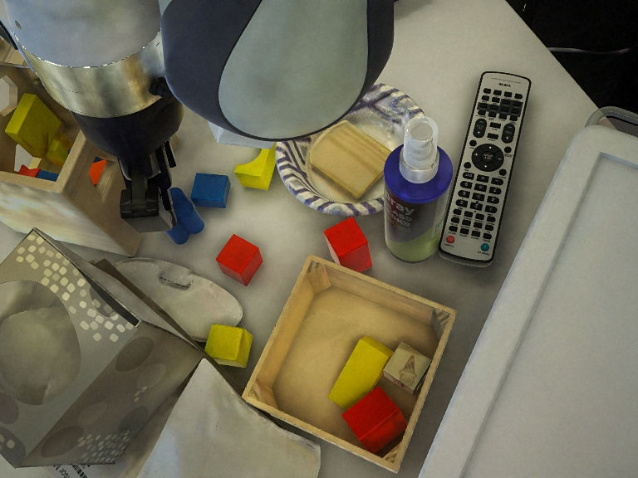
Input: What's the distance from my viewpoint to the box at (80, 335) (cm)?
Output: 38.2 centimeters
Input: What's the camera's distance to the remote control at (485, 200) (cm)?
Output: 55.6 centimeters
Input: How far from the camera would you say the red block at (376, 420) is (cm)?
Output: 47.6 centimeters
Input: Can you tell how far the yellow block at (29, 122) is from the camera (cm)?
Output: 57.3 centimeters
